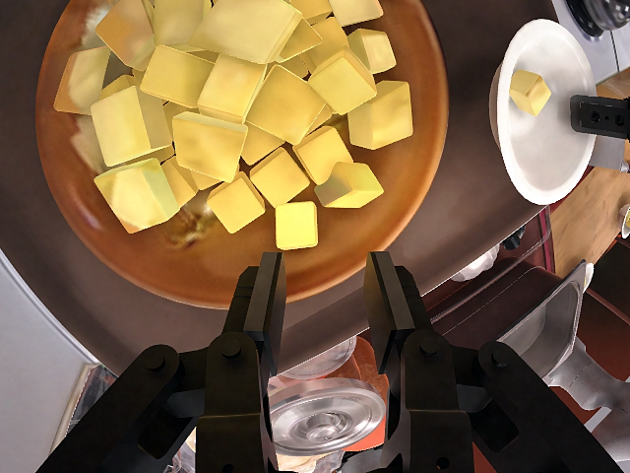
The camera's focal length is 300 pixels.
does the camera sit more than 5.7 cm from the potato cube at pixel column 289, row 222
yes

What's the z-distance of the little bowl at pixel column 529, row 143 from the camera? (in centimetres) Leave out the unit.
14.1

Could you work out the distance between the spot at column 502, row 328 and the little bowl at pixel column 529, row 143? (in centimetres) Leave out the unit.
27.1

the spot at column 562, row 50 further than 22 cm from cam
no

